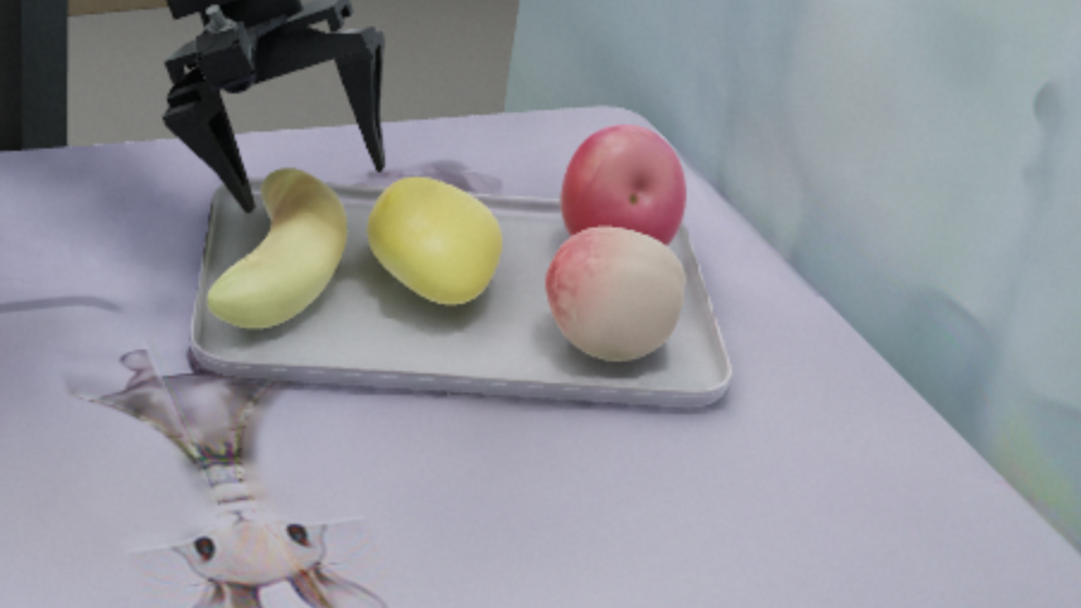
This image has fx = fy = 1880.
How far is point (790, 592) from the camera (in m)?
0.903
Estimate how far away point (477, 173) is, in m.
1.263
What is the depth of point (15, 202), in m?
1.178
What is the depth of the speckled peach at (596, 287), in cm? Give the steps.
Physical size ≈ 7.6 cm
Endpoints: (547, 271), (678, 315)
Apparent size = √((678 − 547)² + (315 − 271)²) = 138 px
Distance from the camera = focal length × physical size ÷ apparent size = 1880 × 7.6 ÷ 138 = 103.5 cm
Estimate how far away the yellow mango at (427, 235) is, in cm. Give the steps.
Physical size ≈ 8.1 cm
Endpoints: (373, 208), (494, 269)
Apparent size = √((494 − 373)² + (269 − 208)²) = 136 px
Distance from the camera = focal length × physical size ÷ apparent size = 1880 × 8.1 ÷ 136 = 112.0 cm
